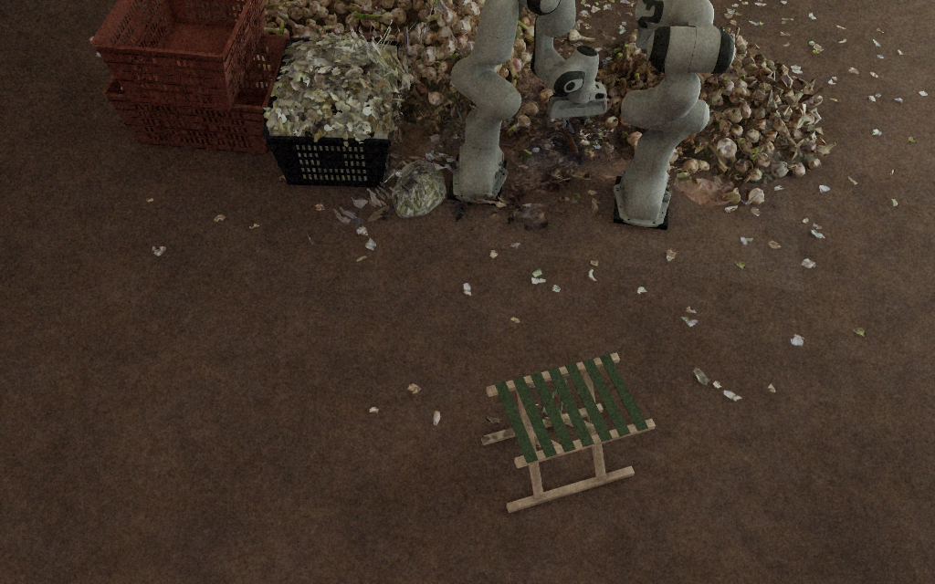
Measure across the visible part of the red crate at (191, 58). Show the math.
Real span: about 48.0 cm
Opposite edges: (100, 55), (254, 55)
Span in pixels = 254 - 100 = 154 px
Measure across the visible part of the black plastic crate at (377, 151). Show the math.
Real span: about 36.1 cm
Opposite edges: (271, 151), (388, 160)
Span in pixels = sqrt((388 - 271)^2 + (160 - 151)^2) = 117 px
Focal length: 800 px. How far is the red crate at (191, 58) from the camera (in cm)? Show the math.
Distance = focal length * real span / span in pixels = 800 * 48.0 / 154 = 249.4 cm
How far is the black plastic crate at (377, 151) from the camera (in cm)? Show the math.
Distance = focal length * real span / span in pixels = 800 * 36.1 / 117 = 246.8 cm
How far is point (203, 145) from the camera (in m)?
2.69
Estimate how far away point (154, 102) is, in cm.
248.4
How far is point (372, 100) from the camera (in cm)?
242.3
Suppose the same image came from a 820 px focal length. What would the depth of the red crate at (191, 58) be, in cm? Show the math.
Distance = focal length * real span / span in pixels = 820 * 48.0 / 154 = 255.6 cm
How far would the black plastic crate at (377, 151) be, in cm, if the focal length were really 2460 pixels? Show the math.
Distance = focal length * real span / span in pixels = 2460 * 36.1 / 117 = 759.0 cm
